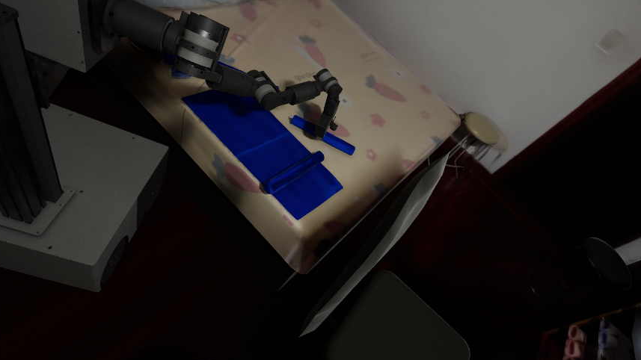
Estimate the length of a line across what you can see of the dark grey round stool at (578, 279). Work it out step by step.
Real size ≈ 36.4 cm
Opposite edges: (565, 250), (589, 302)
Apparent size = sqrt((589 - 565)^2 + (302 - 250)^2) = 57 px
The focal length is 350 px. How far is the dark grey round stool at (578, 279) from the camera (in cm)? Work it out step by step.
Depth = focal length * real size / apparent size = 350 * 36.4 / 57 = 223.5 cm
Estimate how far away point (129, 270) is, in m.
1.476
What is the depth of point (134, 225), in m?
1.466
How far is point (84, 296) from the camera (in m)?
1.358
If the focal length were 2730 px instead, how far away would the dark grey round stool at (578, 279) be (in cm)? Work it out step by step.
Depth = focal length * real size / apparent size = 2730 * 36.4 / 57 = 1743.4 cm
